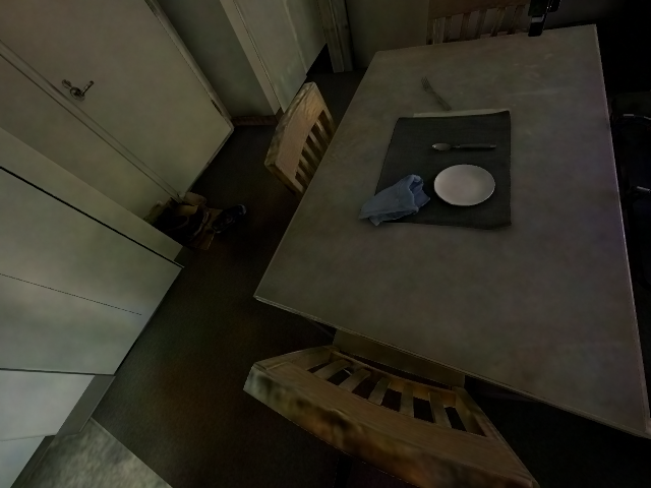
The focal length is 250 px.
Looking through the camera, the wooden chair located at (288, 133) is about 0.808 meters away.
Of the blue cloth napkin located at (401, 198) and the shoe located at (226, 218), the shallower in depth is the blue cloth napkin.
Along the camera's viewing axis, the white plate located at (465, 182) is 0.658 meters out.
